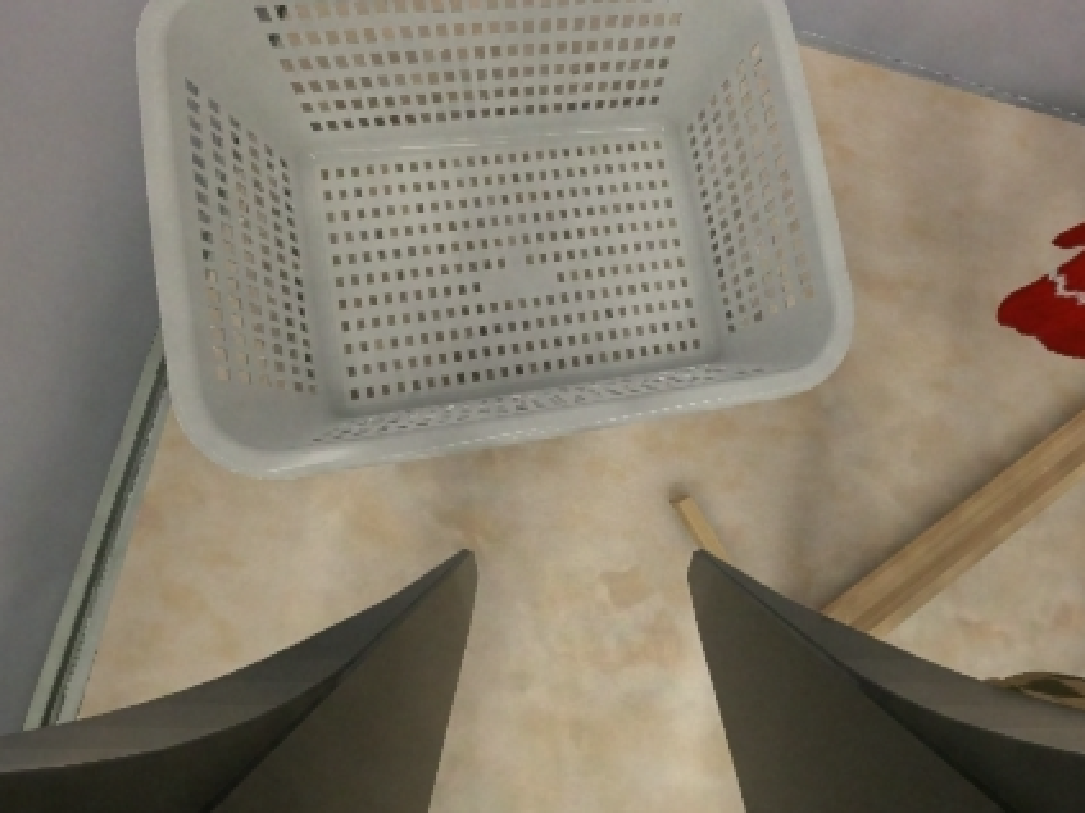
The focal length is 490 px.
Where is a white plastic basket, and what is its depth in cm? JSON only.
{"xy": [711, 50], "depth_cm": 32.7}
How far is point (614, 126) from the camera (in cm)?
37.9
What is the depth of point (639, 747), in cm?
33.9
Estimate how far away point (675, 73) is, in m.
0.348
